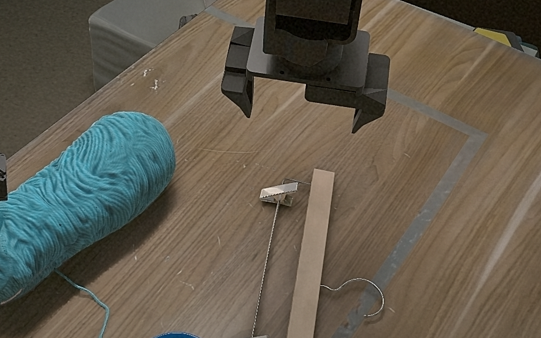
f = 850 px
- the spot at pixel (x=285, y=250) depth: 98 centimeters.
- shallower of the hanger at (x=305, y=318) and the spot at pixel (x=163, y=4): The hanger at (x=305, y=318).
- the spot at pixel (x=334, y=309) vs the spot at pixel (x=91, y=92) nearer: The spot at pixel (x=334, y=309).
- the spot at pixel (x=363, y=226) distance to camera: 102 centimeters.
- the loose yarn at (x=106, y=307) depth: 90 centimeters.
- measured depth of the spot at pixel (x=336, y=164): 109 centimeters.
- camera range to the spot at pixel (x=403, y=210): 104 centimeters.
